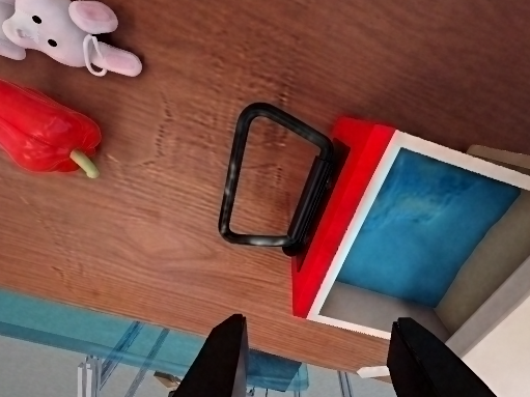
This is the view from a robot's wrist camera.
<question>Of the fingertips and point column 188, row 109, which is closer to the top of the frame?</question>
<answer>Point column 188, row 109.</answer>
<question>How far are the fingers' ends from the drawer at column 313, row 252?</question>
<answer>1.9in.</answer>
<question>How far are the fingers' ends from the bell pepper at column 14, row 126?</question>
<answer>8.1in.</answer>
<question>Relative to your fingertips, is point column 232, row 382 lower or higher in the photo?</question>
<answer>Lower.</answer>
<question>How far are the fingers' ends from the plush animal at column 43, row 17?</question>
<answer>8.5in.</answer>
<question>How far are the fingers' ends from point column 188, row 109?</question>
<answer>6.8in.</answer>
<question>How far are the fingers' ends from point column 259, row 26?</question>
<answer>7.2in.</answer>
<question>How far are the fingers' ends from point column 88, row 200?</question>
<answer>8.9in.</answer>
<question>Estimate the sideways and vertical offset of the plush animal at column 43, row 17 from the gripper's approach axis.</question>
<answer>Left by 5.8in, then up by 5.0in.</answer>
